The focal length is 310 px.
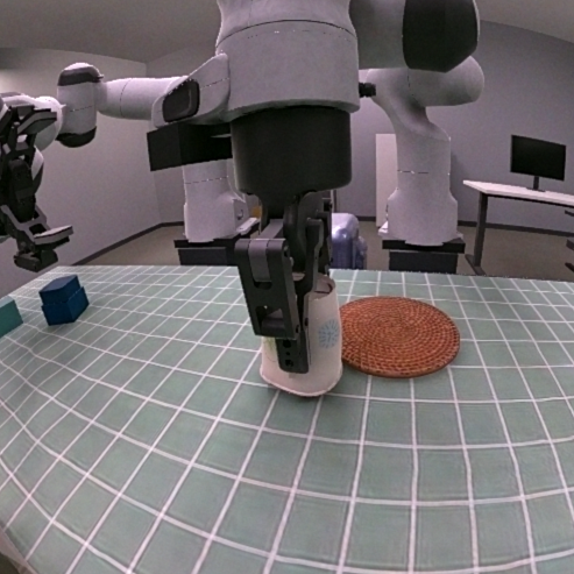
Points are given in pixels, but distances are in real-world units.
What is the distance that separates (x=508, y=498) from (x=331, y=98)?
0.851 ft

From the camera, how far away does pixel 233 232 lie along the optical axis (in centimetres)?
71.5

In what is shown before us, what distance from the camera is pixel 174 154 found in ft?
0.52

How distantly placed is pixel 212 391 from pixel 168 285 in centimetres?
29.5

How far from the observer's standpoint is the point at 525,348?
25.1 centimetres

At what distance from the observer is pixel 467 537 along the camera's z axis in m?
0.11

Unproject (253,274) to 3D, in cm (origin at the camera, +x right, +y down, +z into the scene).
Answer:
(-1.7, -0.6, 14.9)

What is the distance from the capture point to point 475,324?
0.31 meters

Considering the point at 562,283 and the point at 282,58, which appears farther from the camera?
the point at 562,283

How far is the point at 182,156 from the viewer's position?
0.16 meters

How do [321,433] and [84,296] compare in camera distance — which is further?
[84,296]

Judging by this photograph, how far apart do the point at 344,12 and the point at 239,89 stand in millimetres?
78

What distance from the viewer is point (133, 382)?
0.28m

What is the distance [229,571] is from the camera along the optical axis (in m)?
0.12

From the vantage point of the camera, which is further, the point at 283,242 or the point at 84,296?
the point at 84,296

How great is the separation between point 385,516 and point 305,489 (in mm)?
54

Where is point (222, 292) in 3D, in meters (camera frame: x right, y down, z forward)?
(-0.097, 0.009, 0.455)
